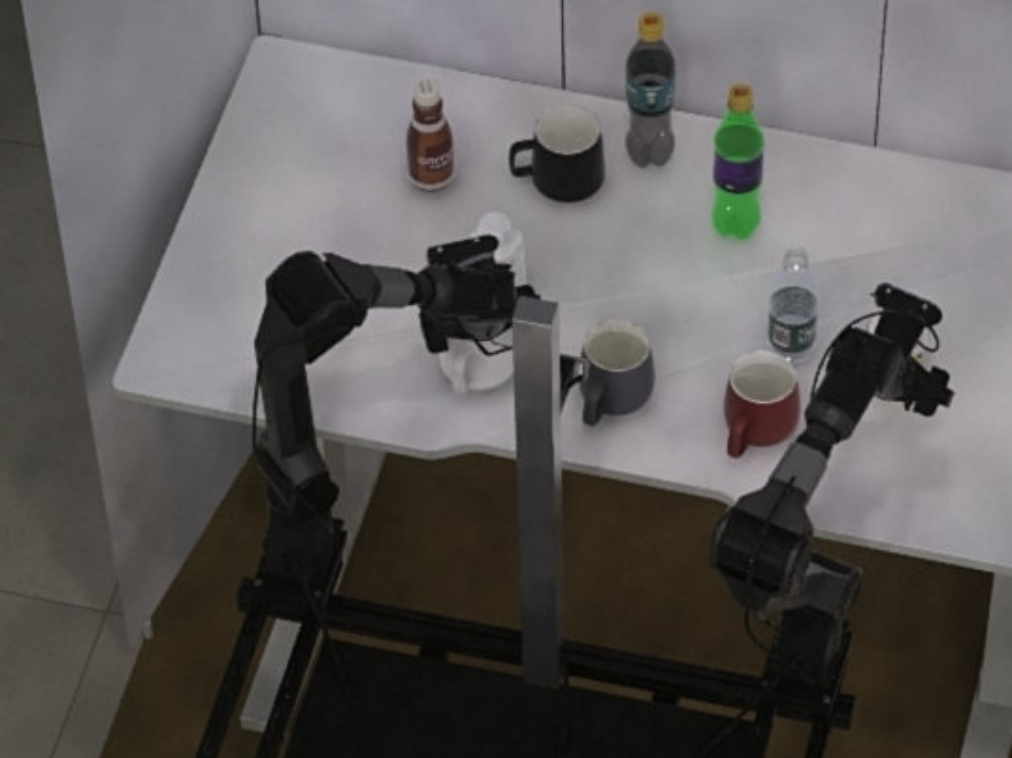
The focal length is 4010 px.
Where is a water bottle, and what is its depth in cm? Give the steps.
Location: (801, 293)
Opposite edges: (769, 303), (817, 306)
Apparent size = sqrt((817 - 769)^2 + (306 - 303)^2) = 48 px
Actual size: about 5.8 cm
Depth = focal length * actual size / apparent size = 4010 * 5.8 / 48 = 484.5 cm
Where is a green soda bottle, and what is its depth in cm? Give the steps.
Location: (741, 170)
Opposite edges: (712, 173), (763, 176)
Apparent size = sqrt((763 - 712)^2 + (176 - 173)^2) = 51 px
Actual size: about 6.1 cm
Depth = focal length * actual size / apparent size = 4010 * 6.1 / 51 = 479.6 cm
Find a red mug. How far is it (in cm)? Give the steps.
Location: (769, 413)
Opposite edges: (762, 350), (762, 446)
Apparent size = 446 - 350 = 96 px
Actual size: about 11.4 cm
Depth = focal length * actual size / apparent size = 4010 * 11.4 / 96 = 476.2 cm
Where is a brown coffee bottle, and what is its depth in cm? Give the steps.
Location: (430, 129)
Opposite edges: (405, 145), (454, 145)
Apparent size = 454 - 405 = 49 px
Actual size: about 6.0 cm
Depth = focal length * actual size / apparent size = 4010 * 6.0 / 49 = 491.0 cm
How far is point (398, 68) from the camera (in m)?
5.143
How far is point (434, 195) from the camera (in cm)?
501.2
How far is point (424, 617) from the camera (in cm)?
469.6
